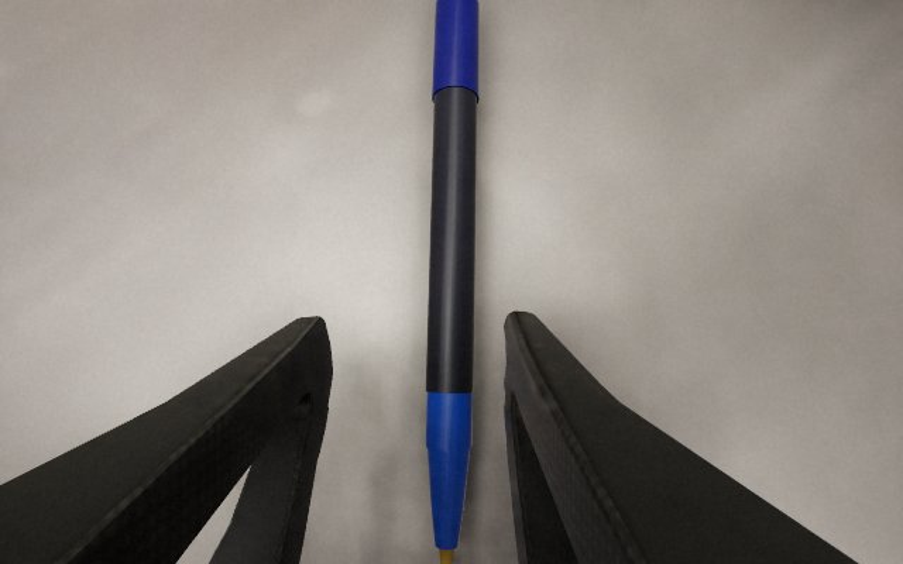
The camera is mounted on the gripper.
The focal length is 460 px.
**Estimate the camera's range to the point at (402, 160). I need it in cm. No need to be exact. Digits only.**
12

**Does the hand's line of travel pass the blue pen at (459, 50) at a distance of 2 cm or less?**
No

**distance from fingertips to the point at (368, 176)? I need it in cm. No need to be exact. Digits only.**
5

**Is the point at (100, 382) left or right of the gripper, and by how much? I need it in cm. No need to be exact. Digits only. Use signs: + is right.**
-8

